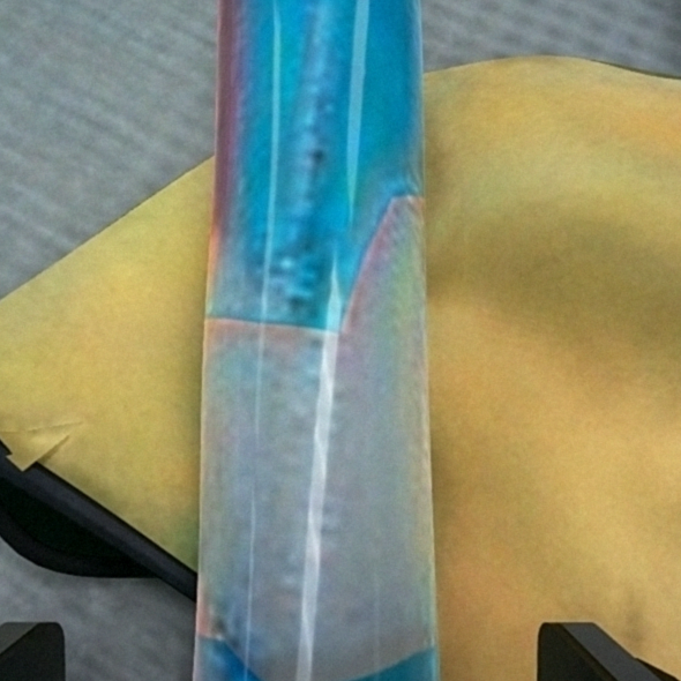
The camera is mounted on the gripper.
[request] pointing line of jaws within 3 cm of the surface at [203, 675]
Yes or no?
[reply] yes
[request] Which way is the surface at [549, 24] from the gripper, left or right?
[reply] right
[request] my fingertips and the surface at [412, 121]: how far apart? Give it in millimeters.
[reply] 105 mm
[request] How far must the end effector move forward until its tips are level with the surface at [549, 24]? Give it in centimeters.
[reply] 9.5 cm
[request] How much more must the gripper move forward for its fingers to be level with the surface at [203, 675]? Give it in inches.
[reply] 0.3 in
